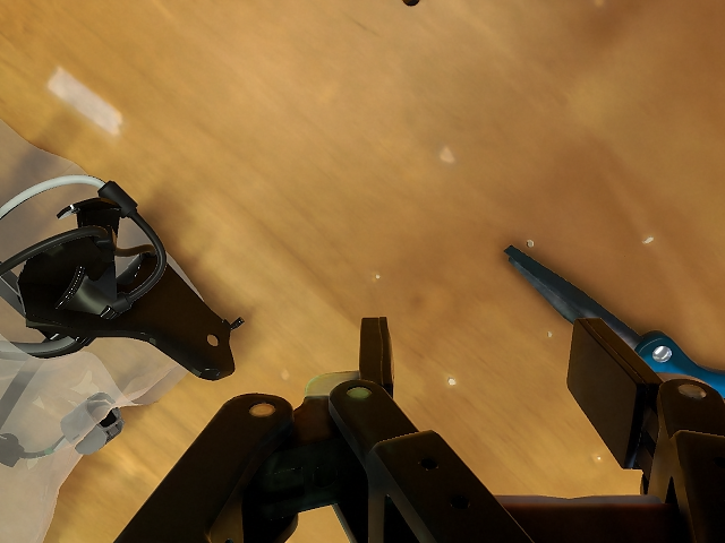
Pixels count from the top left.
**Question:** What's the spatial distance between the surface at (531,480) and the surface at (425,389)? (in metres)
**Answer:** 0.084 m

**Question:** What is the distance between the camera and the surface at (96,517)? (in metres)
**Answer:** 0.372 m

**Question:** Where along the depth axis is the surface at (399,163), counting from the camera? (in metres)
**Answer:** 0.304 m

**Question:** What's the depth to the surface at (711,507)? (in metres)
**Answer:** 0.082 m

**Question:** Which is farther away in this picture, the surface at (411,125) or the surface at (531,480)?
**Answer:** the surface at (531,480)

